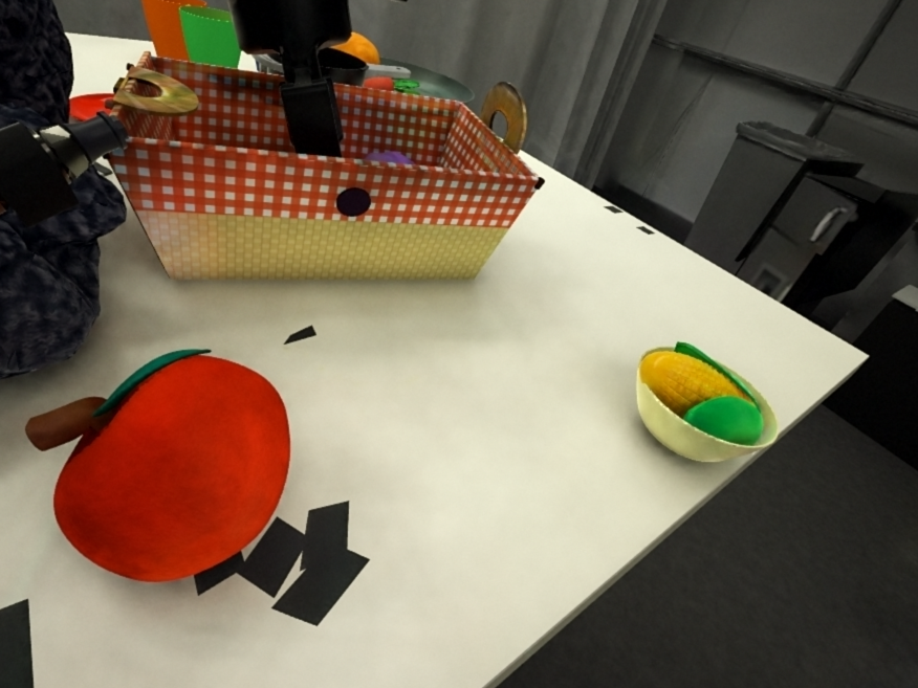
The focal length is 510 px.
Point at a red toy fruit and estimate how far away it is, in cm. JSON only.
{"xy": [150, 476], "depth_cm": 15.4}
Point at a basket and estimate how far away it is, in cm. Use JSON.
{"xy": [210, 165], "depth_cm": 27.8}
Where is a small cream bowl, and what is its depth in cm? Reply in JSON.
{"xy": [696, 444], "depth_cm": 27.7}
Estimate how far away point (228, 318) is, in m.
0.312
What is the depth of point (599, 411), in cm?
32.2
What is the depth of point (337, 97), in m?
0.443
